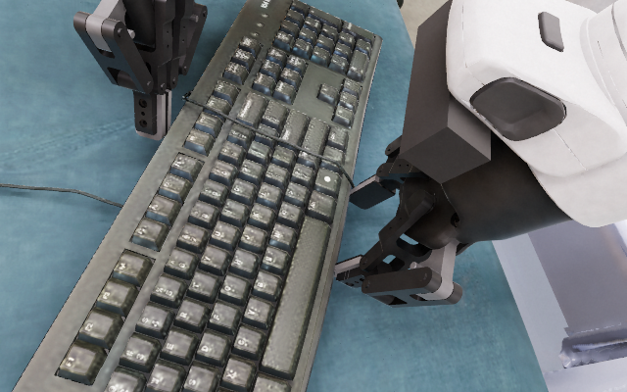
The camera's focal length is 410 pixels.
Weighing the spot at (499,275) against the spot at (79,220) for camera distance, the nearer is the spot at (79,220).
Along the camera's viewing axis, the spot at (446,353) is 14in out.
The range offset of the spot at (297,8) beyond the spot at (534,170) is 10in.
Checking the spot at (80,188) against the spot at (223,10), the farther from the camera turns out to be the spot at (223,10).
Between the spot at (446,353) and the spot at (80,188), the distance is 13in.
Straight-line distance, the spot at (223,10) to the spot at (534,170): 15in.
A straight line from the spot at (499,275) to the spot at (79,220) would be 15in long.
